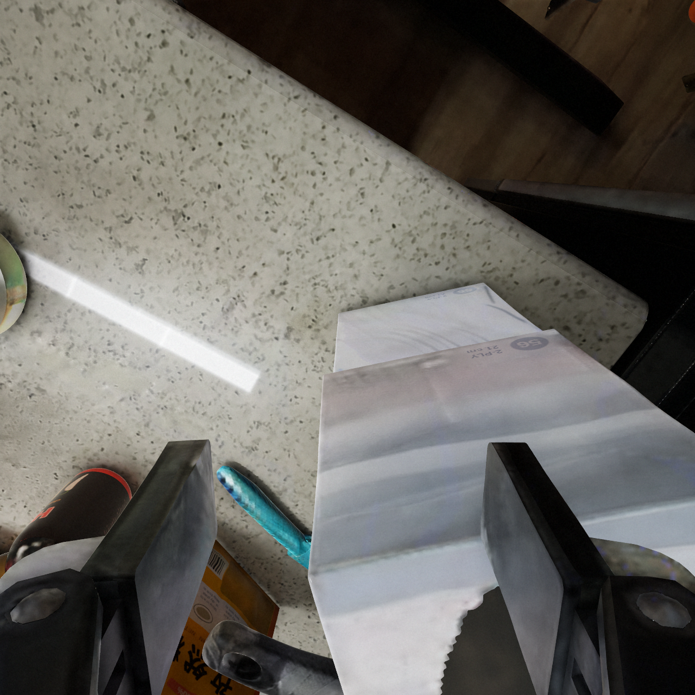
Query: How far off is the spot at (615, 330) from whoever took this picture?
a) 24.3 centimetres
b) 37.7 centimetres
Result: b
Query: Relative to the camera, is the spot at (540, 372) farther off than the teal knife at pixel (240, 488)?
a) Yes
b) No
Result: b
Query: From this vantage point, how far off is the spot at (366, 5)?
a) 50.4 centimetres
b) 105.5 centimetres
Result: b
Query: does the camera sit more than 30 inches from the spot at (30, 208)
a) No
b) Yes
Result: a
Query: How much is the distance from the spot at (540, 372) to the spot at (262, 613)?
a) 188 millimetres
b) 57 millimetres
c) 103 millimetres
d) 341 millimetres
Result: d
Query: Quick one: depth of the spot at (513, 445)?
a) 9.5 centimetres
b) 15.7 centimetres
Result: a
